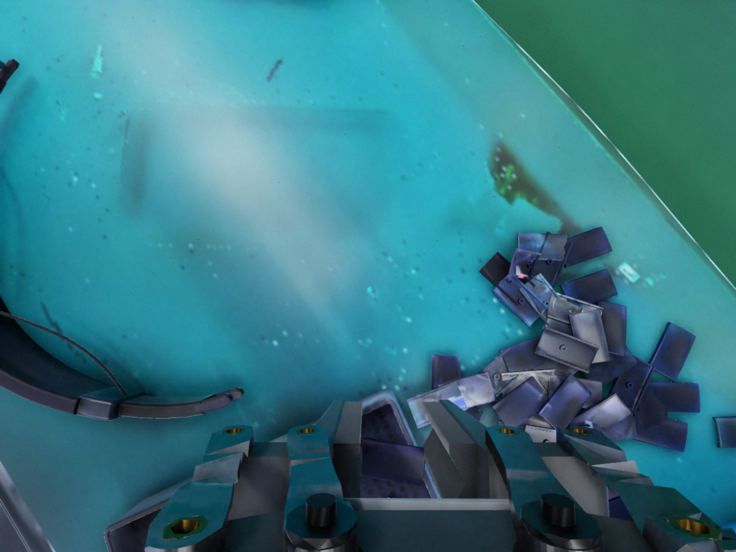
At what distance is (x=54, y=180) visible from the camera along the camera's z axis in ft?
0.716

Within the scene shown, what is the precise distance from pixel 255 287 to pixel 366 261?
65 millimetres

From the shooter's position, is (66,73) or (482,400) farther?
(66,73)

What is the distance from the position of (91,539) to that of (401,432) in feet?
0.574

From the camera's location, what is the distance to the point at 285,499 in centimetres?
9.2

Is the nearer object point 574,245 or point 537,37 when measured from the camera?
point 574,245

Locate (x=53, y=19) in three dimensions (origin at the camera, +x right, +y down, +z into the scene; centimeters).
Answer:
(-19.9, -16.2, 23.1)

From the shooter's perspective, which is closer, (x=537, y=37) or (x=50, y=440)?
(x=50, y=440)

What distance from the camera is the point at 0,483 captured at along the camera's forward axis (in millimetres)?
199

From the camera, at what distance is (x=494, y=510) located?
67 millimetres

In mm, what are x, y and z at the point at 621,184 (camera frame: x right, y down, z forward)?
(147, -53, 212)

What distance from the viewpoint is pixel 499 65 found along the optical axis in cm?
22.2

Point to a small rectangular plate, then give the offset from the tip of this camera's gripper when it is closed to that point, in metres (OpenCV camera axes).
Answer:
(389, 456), offset (-0.002, 0.010, -0.004)

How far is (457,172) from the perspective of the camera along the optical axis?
215 millimetres

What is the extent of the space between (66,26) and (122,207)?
0.414ft

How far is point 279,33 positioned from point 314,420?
0.232 meters

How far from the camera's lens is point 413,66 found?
22.3 cm

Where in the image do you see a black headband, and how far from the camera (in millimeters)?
(49,390), 172 millimeters

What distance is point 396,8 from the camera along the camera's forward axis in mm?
228
